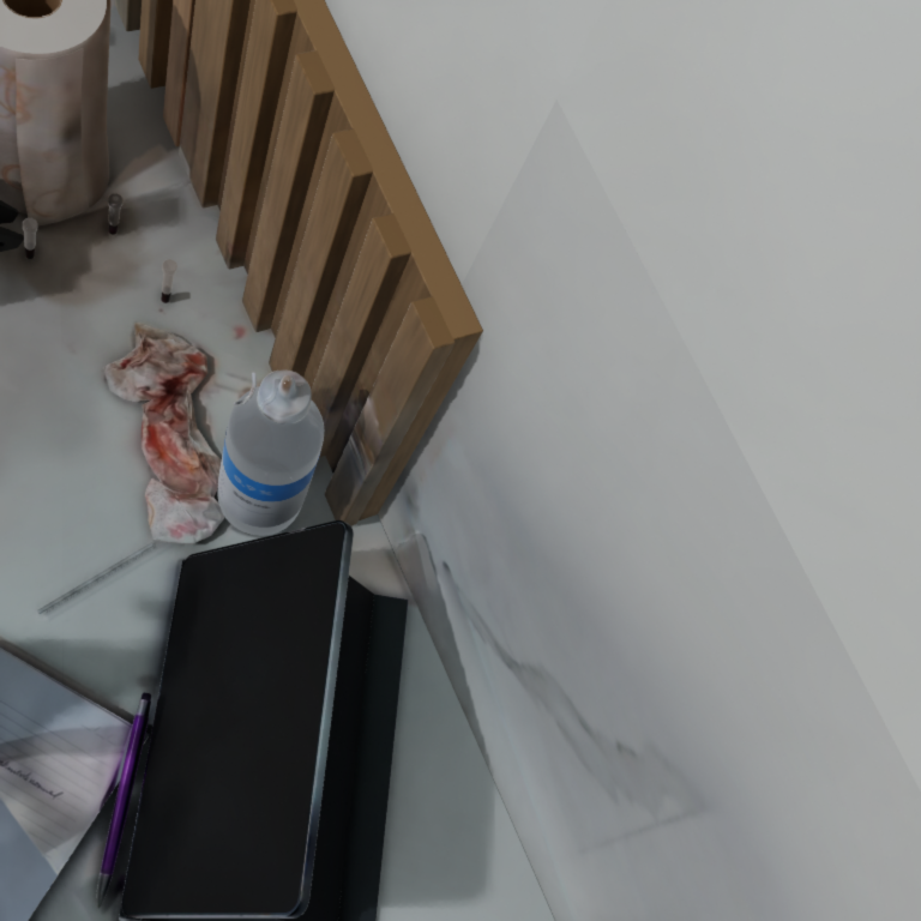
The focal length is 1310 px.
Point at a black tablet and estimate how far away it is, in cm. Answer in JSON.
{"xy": [272, 764], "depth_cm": 86.2}
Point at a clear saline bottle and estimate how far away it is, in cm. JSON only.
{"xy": [259, 500], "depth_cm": 96.2}
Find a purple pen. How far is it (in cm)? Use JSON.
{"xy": [109, 853], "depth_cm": 91.1}
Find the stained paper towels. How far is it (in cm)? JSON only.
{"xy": [182, 511], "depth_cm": 100.9}
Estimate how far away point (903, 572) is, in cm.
51.4
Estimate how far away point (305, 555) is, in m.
0.92
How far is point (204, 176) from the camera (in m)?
1.10
